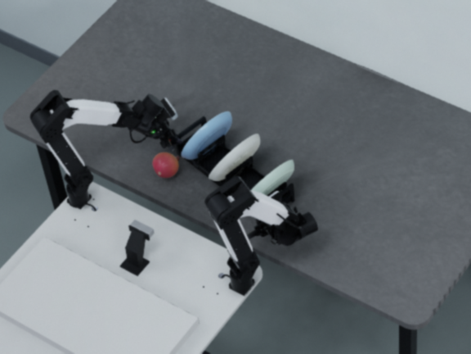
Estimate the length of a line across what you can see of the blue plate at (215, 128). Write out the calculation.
Physical span: about 18.9 cm
Edges: (182, 156), (231, 116)
Span in pixels = sqrt((231 - 182)^2 + (156 - 116)^2) = 63 px
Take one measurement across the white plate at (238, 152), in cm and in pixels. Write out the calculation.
Physical span: about 19.0 cm
Edges: (210, 179), (259, 137)
Span in pixels = sqrt((259 - 210)^2 + (179 - 137)^2) = 65 px
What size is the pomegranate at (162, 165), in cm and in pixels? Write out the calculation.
Physical span: about 7.8 cm
Edges: (152, 165), (178, 165)
Span in pixels = 178 - 152 = 26 px
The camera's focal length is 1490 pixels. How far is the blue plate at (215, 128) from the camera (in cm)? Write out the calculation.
Depth = focal length * physical span / span in pixels = 1490 * 18.9 / 63 = 447.0 cm
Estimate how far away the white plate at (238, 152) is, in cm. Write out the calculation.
Depth = focal length * physical span / span in pixels = 1490 * 19.0 / 65 = 435.5 cm
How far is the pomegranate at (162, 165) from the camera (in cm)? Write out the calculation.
Depth = focal length * physical span / span in pixels = 1490 * 7.8 / 26 = 447.0 cm
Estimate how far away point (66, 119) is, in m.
4.189
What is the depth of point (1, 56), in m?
5.962
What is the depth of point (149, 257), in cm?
432.2
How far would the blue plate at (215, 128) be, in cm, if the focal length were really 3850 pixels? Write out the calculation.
Depth = focal length * physical span / span in pixels = 3850 * 18.9 / 63 = 1155.0 cm
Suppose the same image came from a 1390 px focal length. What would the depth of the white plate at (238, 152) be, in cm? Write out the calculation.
Depth = focal length * physical span / span in pixels = 1390 * 19.0 / 65 = 406.3 cm
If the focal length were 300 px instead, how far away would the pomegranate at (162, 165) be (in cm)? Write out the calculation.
Depth = focal length * physical span / span in pixels = 300 * 7.8 / 26 = 90.0 cm
